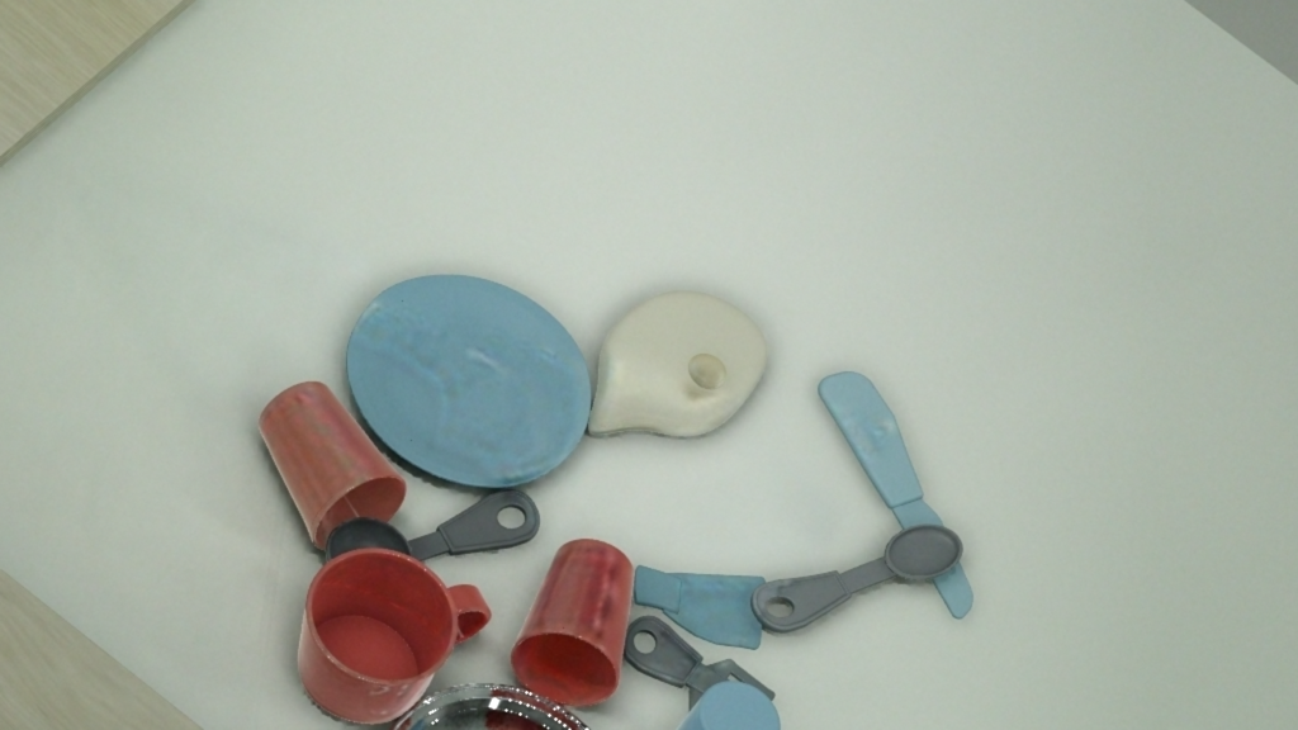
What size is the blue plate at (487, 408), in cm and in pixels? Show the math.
Physical size ≈ 10.0 cm
Edges: (356, 323), (581, 436)
Size in pixels = √((581 − 356)² + (436 − 323)²) = 252 px
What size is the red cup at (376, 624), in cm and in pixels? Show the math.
Physical size ≈ 6.5 cm
Edges: (311, 697), (429, 568)
Size in pixels = √((429 − 311)² + (697 − 568)²) = 175 px
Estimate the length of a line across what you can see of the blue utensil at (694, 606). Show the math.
Physical size ≈ 4.9 cm
Edges: (633, 601), (752, 612)
Size in pixels = √((752 − 633)² + (612 − 601)²) = 120 px
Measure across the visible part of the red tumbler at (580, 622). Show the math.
Physical size ≈ 3.8 cm
Edges: (533, 601), (624, 642)
Size in pixels = √((624 − 533)² + (642 − 601)²) = 100 px
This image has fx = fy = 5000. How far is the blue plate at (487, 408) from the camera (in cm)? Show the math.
Depth = focal length × physical size / size in pixels = 5000 × 10.0 / 252 = 198.4 cm
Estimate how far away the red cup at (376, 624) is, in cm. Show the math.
Depth = focal length × physical size / size in pixels = 5000 × 6.5 / 175 = 185.7 cm
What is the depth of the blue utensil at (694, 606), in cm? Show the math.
Depth = focal length × physical size / size in pixels = 5000 × 4.9 / 120 = 204.2 cm
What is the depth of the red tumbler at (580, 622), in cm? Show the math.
Depth = focal length × physical size / size in pixels = 5000 × 3.8 / 100 = 190.0 cm
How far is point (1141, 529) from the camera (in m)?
2.039
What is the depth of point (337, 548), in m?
1.918
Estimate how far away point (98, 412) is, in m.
1.927
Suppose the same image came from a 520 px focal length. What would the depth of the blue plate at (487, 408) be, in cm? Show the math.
Depth = focal length × physical size / size in pixels = 520 × 10.0 / 252 = 20.6 cm
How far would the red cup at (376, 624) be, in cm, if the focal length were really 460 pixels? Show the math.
Depth = focal length × physical size / size in pixels = 460 × 6.5 / 175 = 17.1 cm
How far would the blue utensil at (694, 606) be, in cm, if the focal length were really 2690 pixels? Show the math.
Depth = focal length × physical size / size in pixels = 2690 × 4.9 / 120 = 109.8 cm
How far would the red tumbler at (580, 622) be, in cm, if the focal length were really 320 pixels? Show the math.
Depth = focal length × physical size / size in pixels = 320 × 3.8 / 100 = 12.2 cm
